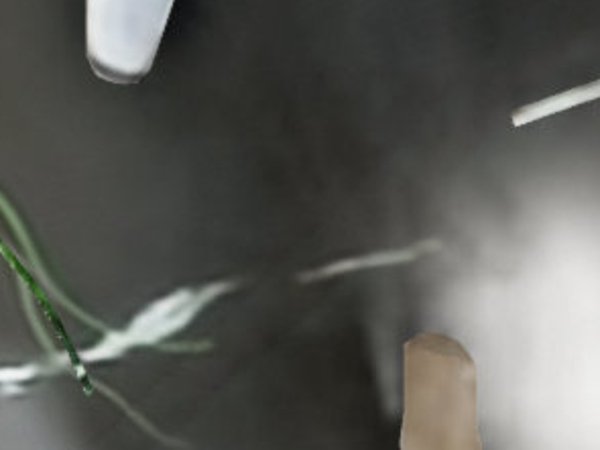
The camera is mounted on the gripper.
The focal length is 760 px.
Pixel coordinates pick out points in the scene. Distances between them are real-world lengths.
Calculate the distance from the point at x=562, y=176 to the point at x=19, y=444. Just about 6.9cm.
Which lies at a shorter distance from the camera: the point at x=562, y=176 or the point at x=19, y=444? The point at x=562, y=176, it seems.
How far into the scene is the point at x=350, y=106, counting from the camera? 7.0cm.
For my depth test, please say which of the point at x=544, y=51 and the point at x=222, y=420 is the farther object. The point at x=222, y=420 sits farther back.
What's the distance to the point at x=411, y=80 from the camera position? 6.8cm.
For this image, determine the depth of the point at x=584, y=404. It's 8.1cm away.
